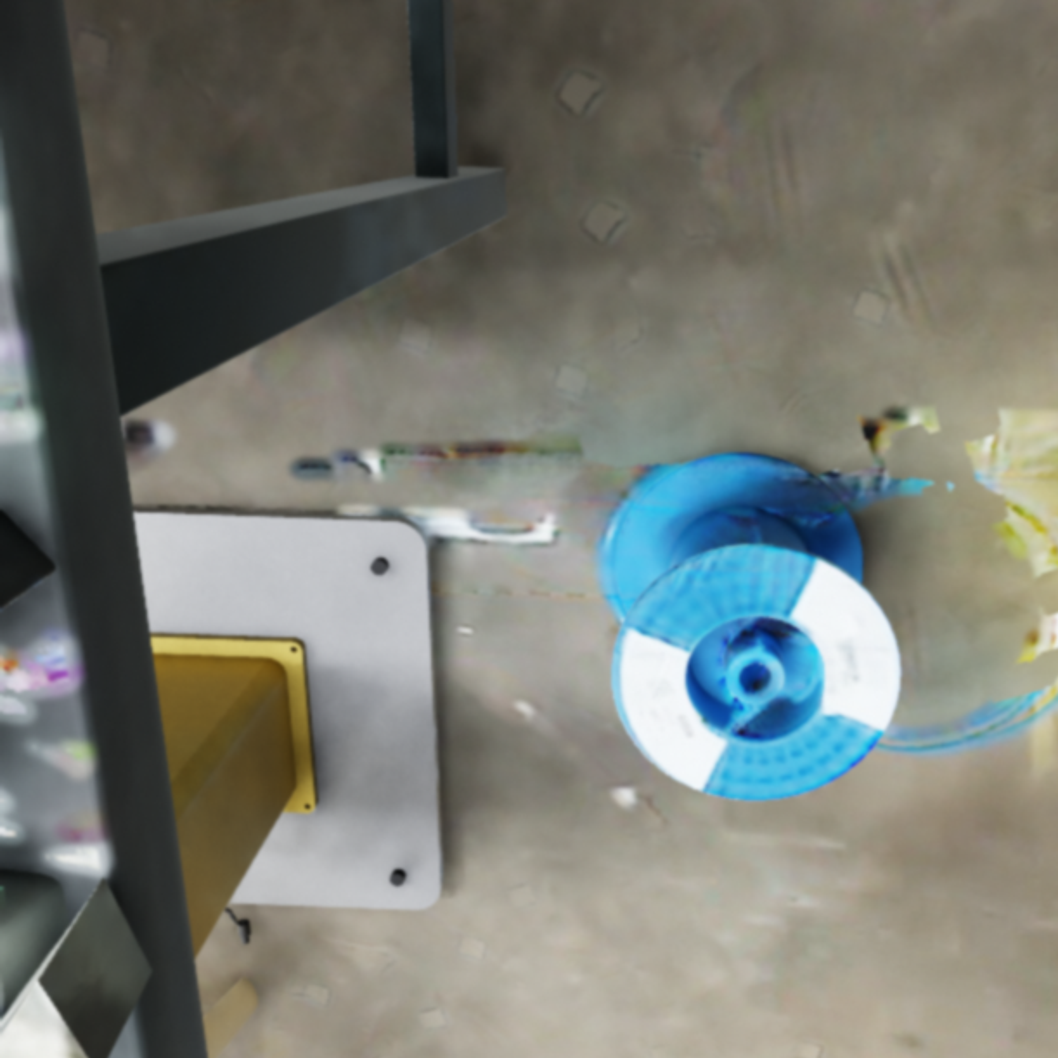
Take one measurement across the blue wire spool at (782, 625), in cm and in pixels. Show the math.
Actual size ≈ 20.7 cm
Endpoints: (622, 625), (889, 625)
Size in the image = 889 - 622 = 267 px
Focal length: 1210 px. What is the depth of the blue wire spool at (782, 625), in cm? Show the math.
Distance from the camera = focal length · actual size / size in the image = 1210 · 20.7 / 267 = 93.8 cm
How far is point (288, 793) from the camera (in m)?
1.22
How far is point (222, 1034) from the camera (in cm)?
133.1
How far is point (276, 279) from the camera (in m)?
0.47
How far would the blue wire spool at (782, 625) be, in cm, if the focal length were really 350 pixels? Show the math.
Distance from the camera = focal length · actual size / size in the image = 350 · 20.7 / 267 = 27.1 cm
